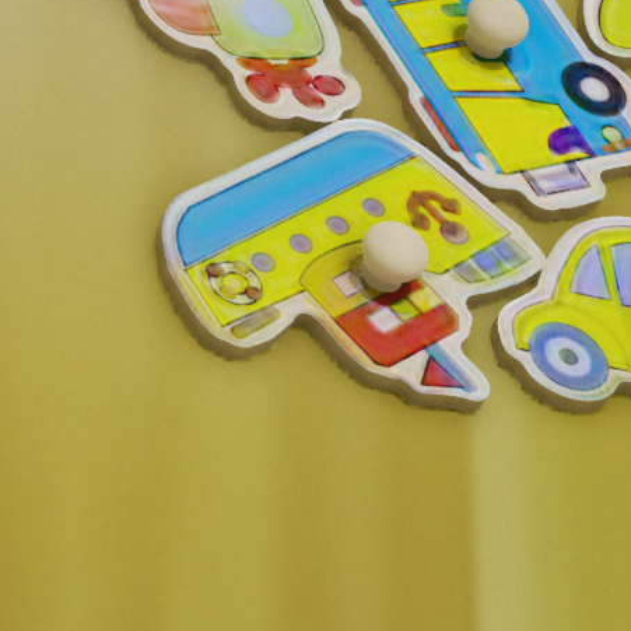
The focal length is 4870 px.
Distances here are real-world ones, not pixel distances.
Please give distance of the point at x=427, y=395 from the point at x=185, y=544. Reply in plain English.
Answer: Straight line: 63 mm.
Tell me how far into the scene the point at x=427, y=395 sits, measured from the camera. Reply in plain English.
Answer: 842 mm or so.
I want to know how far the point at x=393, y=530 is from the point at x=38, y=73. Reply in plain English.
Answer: That's roughly 108 mm.
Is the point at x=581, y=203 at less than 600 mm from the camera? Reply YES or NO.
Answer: NO.
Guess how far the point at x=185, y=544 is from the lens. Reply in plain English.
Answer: That's 801 mm.
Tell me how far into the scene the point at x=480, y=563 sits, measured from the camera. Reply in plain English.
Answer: The point at x=480, y=563 sits about 825 mm away.
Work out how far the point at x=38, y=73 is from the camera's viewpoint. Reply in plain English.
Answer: Around 860 mm.
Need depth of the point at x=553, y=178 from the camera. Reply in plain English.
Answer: 891 mm, roughly.
